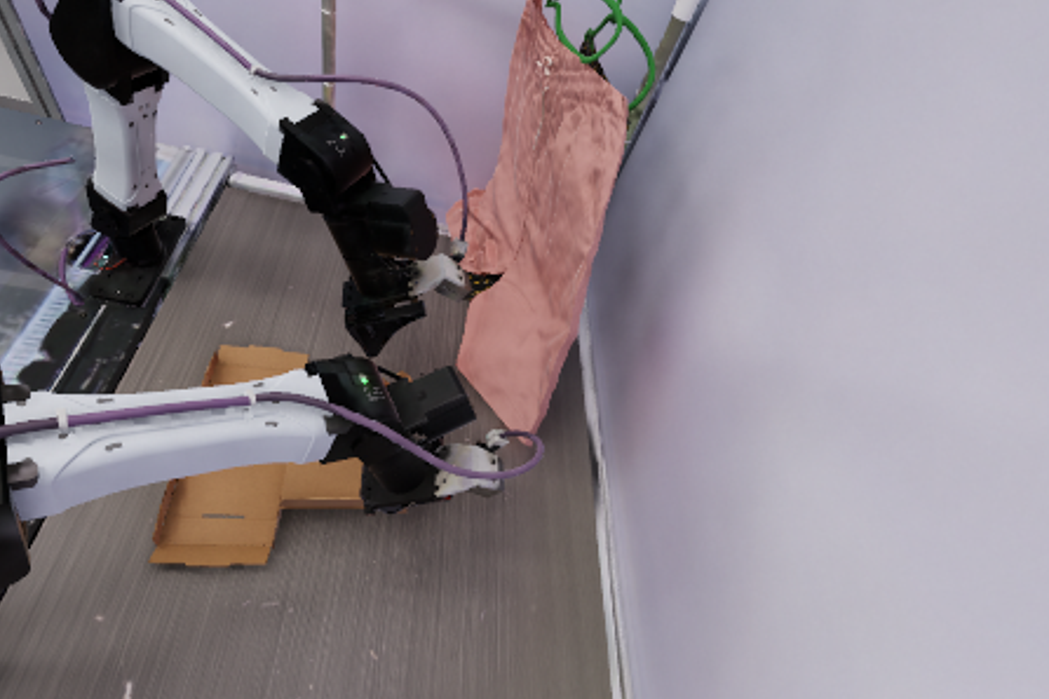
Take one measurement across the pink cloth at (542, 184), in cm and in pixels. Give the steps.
True span ≈ 49.3 cm
Endpoints: (488, 403), (575, 54)
Apparent span = √((575 - 488)² + (403 - 54)²) = 360 px
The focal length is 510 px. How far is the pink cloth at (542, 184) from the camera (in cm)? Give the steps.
Depth = focal length × true span / apparent span = 510 × 49.3 / 360 = 69.8 cm
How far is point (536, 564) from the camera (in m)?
0.716
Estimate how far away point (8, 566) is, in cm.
30.4
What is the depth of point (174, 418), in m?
0.326
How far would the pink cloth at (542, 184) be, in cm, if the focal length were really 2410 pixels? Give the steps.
Depth = focal length × true span / apparent span = 2410 × 49.3 / 360 = 330.0 cm
